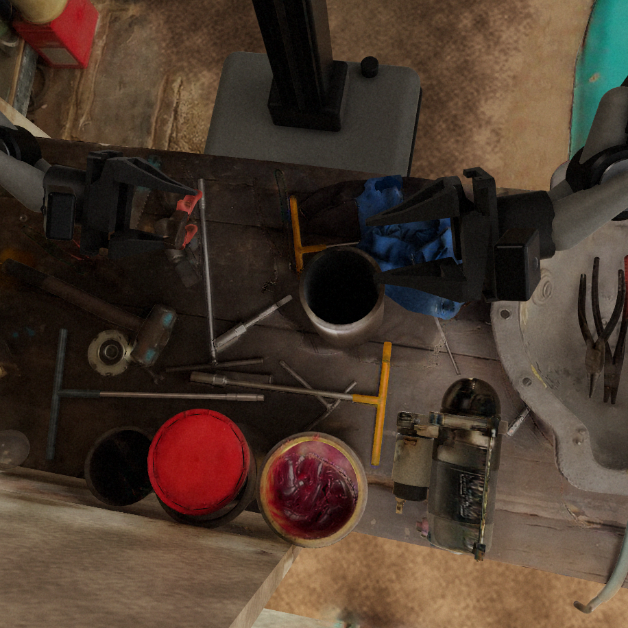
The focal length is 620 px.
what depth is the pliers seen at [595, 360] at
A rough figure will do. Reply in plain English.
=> It's 71 cm away.
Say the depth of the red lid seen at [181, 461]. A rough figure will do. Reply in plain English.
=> Roughly 63 cm.
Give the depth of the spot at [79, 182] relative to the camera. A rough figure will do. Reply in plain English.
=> I'd estimate 60 cm.
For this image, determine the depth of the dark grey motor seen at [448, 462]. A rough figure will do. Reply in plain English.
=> About 70 cm from the camera.
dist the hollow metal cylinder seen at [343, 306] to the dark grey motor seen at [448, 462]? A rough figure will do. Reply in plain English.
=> The distance is about 24 cm.
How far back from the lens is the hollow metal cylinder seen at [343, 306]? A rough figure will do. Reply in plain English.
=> I'd estimate 81 cm.
